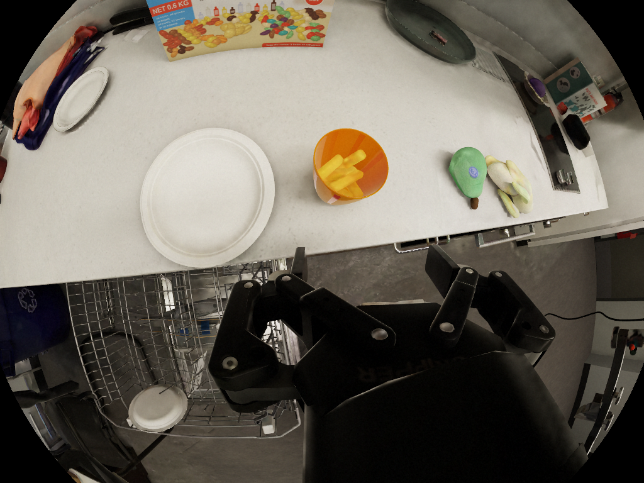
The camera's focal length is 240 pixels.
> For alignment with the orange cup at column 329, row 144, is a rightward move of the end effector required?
No.
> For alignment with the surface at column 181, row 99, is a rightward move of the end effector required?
No.
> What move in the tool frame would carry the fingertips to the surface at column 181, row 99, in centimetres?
Left: 24.8 centimetres, up: 16.5 centimetres, forward: 18.2 centimetres.
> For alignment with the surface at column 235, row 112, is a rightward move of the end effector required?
No.
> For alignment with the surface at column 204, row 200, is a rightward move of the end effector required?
No.
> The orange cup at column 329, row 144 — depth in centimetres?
24.4 centimetres.
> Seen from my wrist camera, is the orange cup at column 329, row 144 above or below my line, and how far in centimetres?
Up: 7.5 centimetres.
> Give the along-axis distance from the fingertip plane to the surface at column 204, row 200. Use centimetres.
10.8 centimetres.
